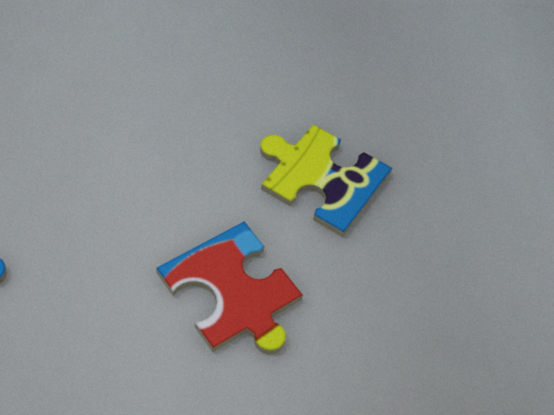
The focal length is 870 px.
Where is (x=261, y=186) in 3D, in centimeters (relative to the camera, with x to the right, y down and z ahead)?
(-0.5, -0.6, 25.7)

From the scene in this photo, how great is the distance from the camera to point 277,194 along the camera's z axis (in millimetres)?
255

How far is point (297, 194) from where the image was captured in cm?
25.8

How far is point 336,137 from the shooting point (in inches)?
10.58

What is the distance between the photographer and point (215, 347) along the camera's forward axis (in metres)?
0.23

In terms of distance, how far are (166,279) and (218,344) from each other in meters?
0.02

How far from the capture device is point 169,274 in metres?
0.24

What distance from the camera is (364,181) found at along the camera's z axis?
10.24 inches

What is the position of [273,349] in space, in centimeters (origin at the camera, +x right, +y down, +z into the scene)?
(-0.1, 3.7, 22.6)

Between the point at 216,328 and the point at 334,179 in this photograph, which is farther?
the point at 334,179

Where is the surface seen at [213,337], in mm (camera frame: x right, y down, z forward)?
(-16, 34, 227)

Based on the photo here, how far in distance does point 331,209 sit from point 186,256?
4.5 cm

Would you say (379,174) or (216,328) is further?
(379,174)

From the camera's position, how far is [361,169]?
26.2 cm

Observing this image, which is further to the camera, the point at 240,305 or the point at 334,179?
the point at 334,179

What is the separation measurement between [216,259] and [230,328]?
2.1cm

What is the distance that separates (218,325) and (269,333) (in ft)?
0.04

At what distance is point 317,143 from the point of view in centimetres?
26.7

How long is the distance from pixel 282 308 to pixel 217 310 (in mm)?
17

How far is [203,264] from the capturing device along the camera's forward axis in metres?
0.24

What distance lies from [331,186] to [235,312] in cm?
5.1
